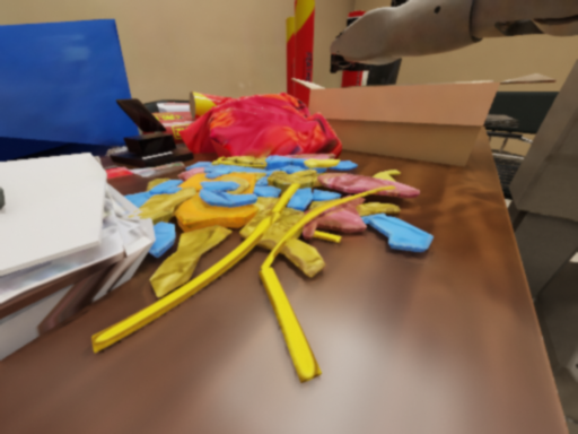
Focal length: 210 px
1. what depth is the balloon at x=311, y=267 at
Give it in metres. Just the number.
0.154
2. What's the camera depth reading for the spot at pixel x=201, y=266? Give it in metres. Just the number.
0.168
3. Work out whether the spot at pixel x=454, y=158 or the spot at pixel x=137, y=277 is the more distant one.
spot at pixel x=454, y=158
